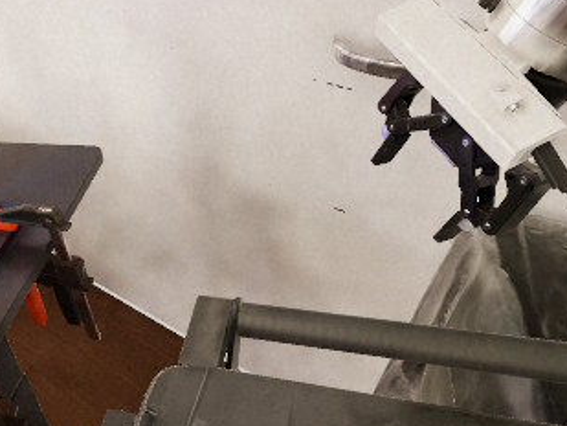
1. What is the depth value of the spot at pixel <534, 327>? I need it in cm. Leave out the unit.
86.9
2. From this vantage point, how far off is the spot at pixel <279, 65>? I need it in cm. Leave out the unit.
92.1
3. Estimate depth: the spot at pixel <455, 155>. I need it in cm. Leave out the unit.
53.3
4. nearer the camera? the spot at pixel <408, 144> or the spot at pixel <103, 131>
spot at pixel <408, 144>
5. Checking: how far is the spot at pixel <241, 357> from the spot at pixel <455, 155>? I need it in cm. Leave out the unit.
103.3
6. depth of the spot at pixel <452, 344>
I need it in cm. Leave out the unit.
44.3
